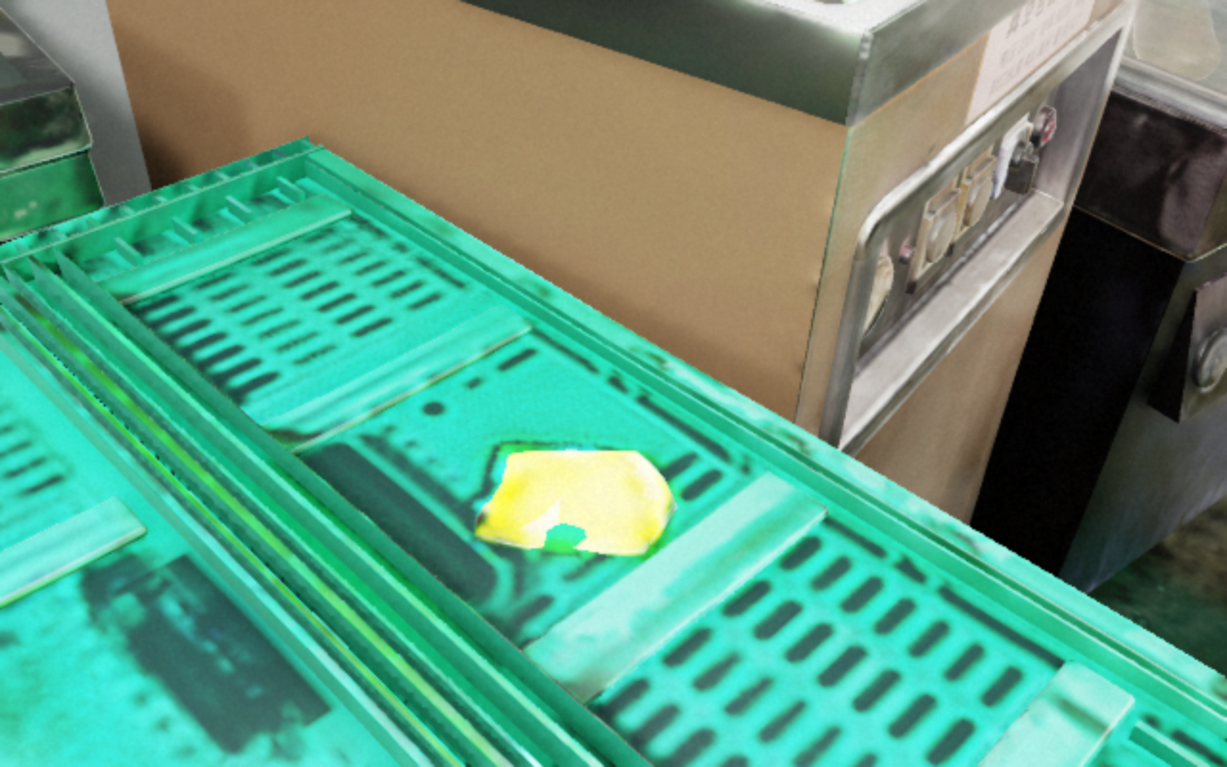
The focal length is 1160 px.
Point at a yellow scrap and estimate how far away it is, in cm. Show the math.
Pixel: (535, 491)
Edge pixels: (494, 494), (676, 506)
Size in the image = sqrt((676 - 494)^2 + (506 - 494)^2) = 182 px
True size: about 7.5 cm
Distance = focal length * true size / size in the image = 1160 * 7.5 / 182 = 47.8 cm
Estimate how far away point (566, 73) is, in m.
0.558
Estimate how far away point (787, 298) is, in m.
0.544
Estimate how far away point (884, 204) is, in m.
0.549
